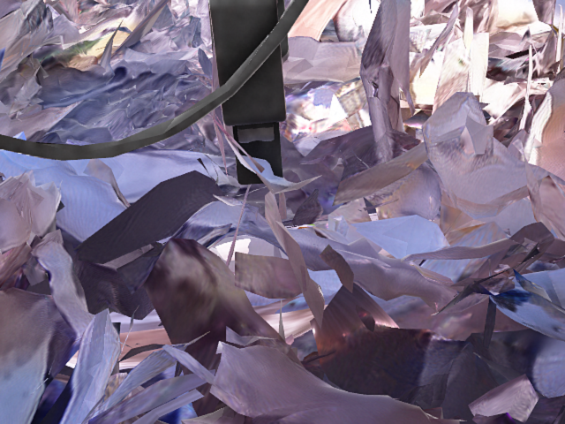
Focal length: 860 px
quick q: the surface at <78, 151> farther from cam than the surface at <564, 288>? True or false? False.
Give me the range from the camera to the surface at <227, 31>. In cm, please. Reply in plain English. About 35.2 centimetres.
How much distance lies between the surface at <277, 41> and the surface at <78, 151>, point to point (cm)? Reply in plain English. About 9.1 centimetres apart.
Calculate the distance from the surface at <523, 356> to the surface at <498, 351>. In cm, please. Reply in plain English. Straight line: 1.5 centimetres.
